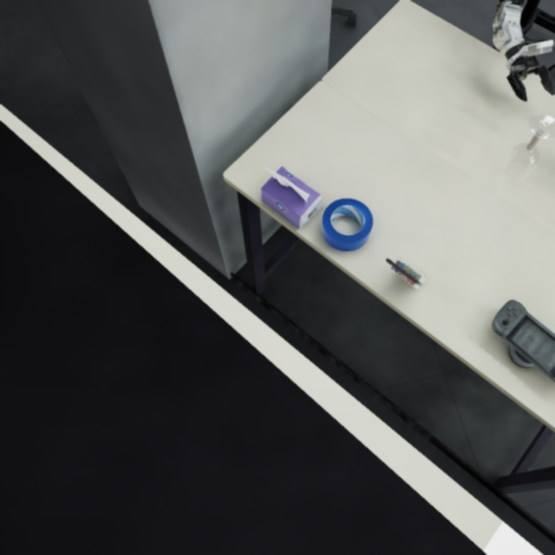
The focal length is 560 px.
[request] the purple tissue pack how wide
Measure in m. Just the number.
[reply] 0.10
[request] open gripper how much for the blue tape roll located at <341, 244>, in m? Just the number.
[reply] 0.12
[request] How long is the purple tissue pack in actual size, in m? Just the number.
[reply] 0.14
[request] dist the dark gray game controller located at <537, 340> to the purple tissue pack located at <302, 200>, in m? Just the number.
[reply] 0.60
